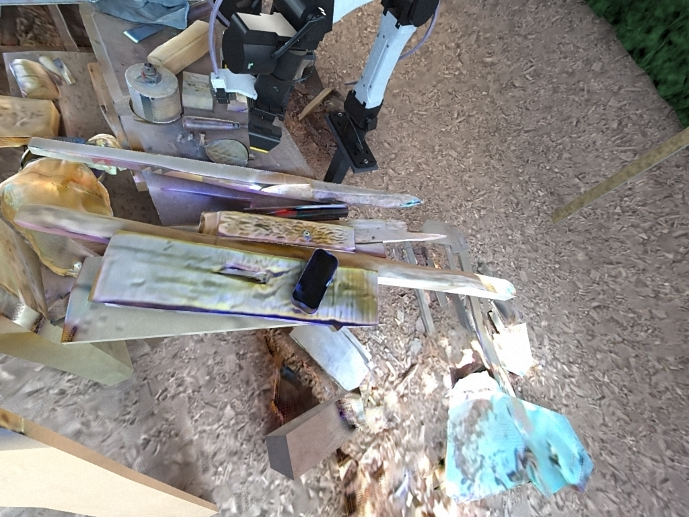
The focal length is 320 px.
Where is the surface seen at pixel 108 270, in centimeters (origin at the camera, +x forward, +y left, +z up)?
(48.4, 35.4, -1.9)

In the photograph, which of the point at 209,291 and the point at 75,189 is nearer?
the point at 209,291

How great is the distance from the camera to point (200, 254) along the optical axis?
538 mm

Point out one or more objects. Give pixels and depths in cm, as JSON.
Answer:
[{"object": "small wooden block", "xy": [197, 85], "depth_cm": 78.8}, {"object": "board", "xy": [112, 322], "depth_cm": 49.6}, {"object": "large rough wooden plank", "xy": [221, 271], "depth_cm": 54.1}, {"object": "cylinder", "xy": [149, 104], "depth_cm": 70.3}, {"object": "long thin wooden strip", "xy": [315, 189], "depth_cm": 78.2}]

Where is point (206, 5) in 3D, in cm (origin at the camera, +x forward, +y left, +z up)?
(93.2, 39.9, 73.0)

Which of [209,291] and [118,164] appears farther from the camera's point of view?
[118,164]

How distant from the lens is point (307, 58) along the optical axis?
1044mm

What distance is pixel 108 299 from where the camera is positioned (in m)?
0.470

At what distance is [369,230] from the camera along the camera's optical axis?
74.8 centimetres

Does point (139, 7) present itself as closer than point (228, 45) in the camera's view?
No

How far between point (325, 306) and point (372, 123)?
0.506m

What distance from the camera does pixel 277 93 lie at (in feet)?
1.843

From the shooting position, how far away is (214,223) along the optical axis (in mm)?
625

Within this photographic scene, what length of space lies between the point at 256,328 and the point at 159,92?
0.555m

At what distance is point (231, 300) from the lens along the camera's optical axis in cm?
52.6

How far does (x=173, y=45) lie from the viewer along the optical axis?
79.4 cm

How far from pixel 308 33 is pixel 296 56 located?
48mm

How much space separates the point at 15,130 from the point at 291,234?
0.648m
